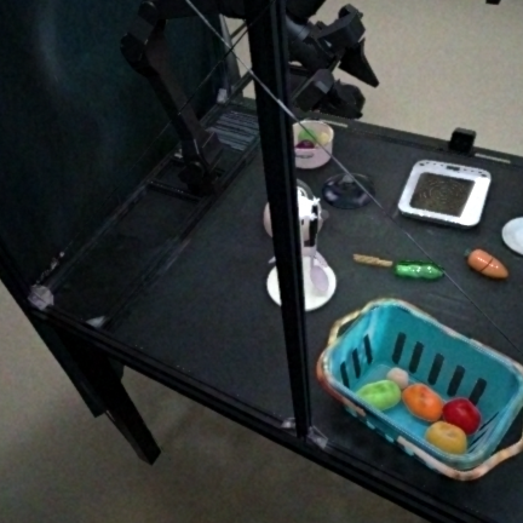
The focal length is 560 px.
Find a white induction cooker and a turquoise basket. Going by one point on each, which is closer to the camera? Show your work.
White induction cooker: pixel (463, 199), depth ≈ 110.4 cm
Turquoise basket: pixel (457, 346), depth ≈ 80.7 cm
Depths: 80.7 < 110.4
Closer to the camera: turquoise basket
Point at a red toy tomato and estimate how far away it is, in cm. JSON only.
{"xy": [459, 409], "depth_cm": 81.0}
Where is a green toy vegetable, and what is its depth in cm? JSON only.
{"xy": [413, 270], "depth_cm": 102.8}
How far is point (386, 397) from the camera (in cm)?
84.7
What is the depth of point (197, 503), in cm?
157.6
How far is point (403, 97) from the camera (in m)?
2.677
